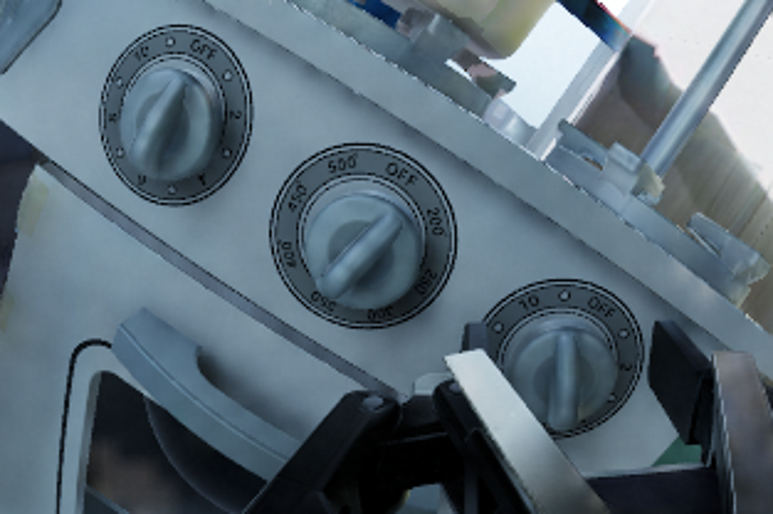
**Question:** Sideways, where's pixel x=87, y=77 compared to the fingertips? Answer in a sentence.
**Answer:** The off-center distance of pixel x=87, y=77 from the gripper centerline is 16.1 centimeters to the left.

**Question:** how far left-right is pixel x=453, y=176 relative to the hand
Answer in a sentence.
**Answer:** I need to move sideways to line up with pixel x=453, y=176, and the move is 3.6 centimeters to the left.

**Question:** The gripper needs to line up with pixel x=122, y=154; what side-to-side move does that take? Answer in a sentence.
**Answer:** Centering the tool tip on pixel x=122, y=154 calls for a sideways translation of 14.7 centimeters to the left.

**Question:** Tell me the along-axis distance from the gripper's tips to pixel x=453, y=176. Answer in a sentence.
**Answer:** The forward distance from the fingertips along the approach axis to pixel x=453, y=176 is 0.8 centimeters.

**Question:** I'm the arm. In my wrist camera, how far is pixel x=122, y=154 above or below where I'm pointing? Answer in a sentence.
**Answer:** To line the gripper up with pixel x=122, y=154 in its own frame, it must move 6.2 centimeters up.

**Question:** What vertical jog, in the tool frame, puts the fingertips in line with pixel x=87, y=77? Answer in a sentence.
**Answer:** Aligning the fingers with pixel x=87, y=77, as seen in the wrist camera, takes a vertical move of 9.0 centimeters up.

